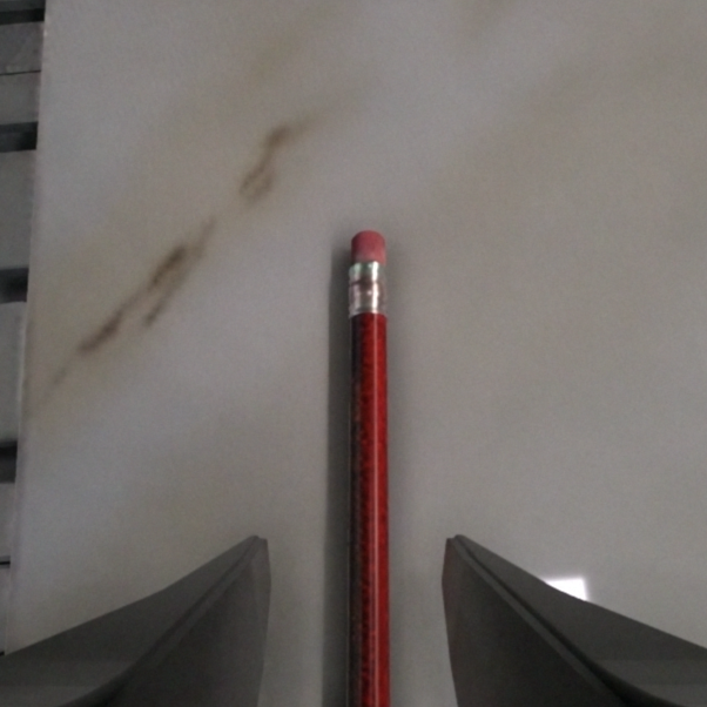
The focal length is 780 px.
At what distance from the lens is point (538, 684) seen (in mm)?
66

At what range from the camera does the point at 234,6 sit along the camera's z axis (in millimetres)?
197

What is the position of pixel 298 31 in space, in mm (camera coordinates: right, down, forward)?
(-14, -80, 193)

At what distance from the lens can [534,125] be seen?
0.179 m

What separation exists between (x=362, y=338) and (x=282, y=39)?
0.086 meters

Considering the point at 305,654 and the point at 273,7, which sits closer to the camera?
the point at 305,654

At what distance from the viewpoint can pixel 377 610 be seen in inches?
5.31

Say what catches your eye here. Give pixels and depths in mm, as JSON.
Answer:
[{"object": "red pencil", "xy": [372, 525], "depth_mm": 140}]

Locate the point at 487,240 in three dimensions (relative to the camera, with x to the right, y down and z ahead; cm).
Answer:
(2.9, -2.4, 16.8)

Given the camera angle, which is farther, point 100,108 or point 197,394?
point 100,108

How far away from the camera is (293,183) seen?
0.176 metres

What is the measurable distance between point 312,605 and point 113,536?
1.60 inches

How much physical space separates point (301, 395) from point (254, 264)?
32 millimetres

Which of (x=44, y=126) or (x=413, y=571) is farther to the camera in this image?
(x=44, y=126)

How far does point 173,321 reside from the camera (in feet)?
0.541

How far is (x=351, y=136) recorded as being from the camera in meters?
0.180

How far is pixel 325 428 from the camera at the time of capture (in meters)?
0.155

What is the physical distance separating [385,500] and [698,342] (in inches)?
2.81
